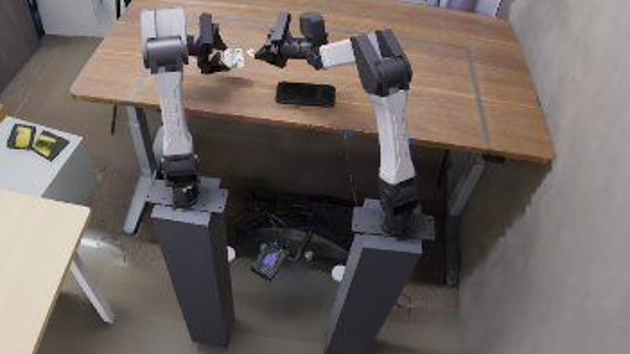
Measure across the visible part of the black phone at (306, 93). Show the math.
Actual size: about 16.9 cm
Endpoints: (276, 91), (335, 96)
Size in the image = sqrt((335 - 276)^2 + (96 - 91)^2) = 59 px
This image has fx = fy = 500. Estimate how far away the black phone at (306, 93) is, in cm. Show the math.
Depth = focal length * actual size / size in the image = 500 * 16.9 / 59 = 143.2 cm
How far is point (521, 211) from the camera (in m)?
1.47
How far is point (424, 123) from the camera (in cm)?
136.3
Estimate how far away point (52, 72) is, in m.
2.89
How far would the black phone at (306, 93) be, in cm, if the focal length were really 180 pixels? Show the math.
Depth = focal length * actual size / size in the image = 180 * 16.9 / 59 = 51.6 cm
